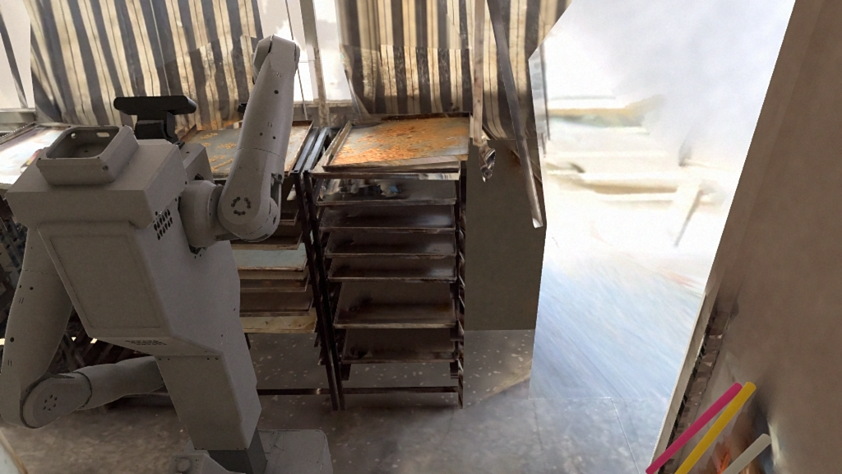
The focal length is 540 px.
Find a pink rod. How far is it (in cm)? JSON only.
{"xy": [705, 420], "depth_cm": 141.6}
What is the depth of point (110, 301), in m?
1.097
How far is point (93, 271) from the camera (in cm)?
105.7
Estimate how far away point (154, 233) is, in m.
1.077
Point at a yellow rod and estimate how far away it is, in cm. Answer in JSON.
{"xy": [731, 410], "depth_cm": 131.9}
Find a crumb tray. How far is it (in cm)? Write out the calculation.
Location: (356, 147)
Endpoints: (333, 146), (469, 134)
Size in pixels = sqrt((469 - 333)^2 + (146 - 134)^2) = 137 px
True size: about 47.1 cm
Distance = focal length * true size / size in pixels = 540 * 47.1 / 137 = 185.6 cm
